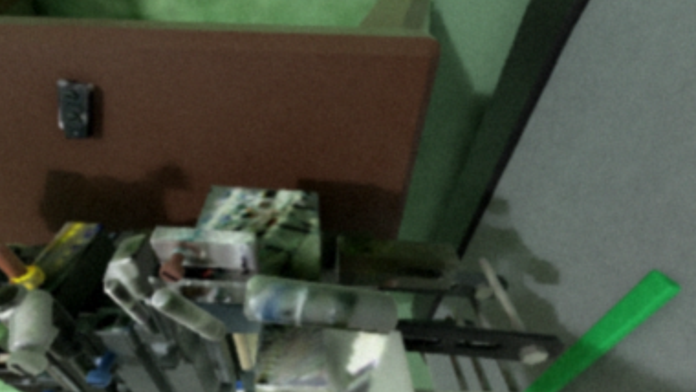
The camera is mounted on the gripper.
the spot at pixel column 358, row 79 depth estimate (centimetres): 12.8
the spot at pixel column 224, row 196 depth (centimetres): 10.2
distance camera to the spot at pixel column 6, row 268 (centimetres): 6.9
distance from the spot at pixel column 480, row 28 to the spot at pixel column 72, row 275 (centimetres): 29.2
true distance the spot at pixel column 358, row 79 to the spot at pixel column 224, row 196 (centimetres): 6.5
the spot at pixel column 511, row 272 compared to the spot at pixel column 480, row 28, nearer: spot at pixel column 511, row 272
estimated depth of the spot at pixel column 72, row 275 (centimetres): 8.0
